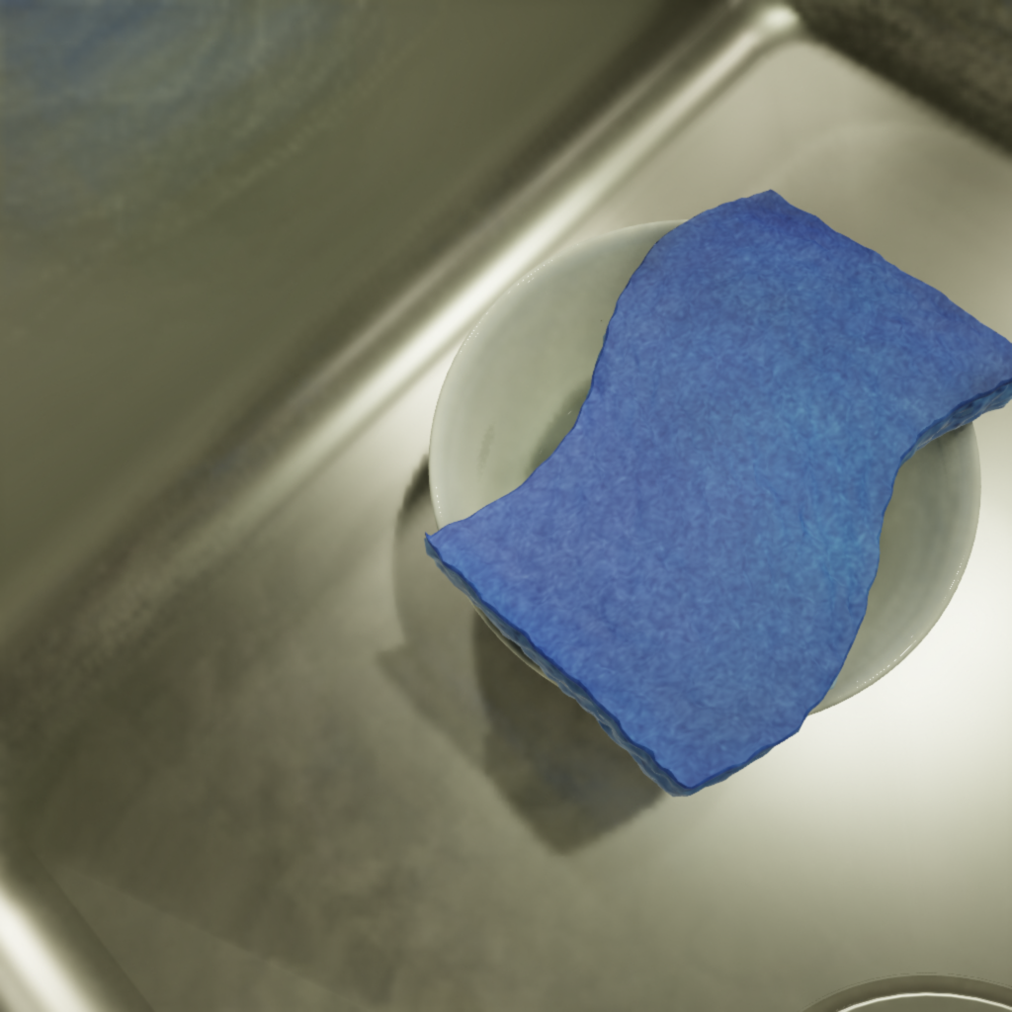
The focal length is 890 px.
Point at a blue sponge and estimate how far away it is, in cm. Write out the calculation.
Position in the image: (720, 354)
Opposite edges: (563, 692), (900, 269)
Size in the image = sqrt((900 - 563)^2 + (692 - 269)^2) = 541 px
True size: about 10.9 cm
Depth = focal length * true size / size in the image = 890 * 10.9 / 541 = 17.9 cm
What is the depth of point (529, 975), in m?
0.208
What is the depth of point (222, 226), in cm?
20.1
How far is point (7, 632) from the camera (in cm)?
22.8
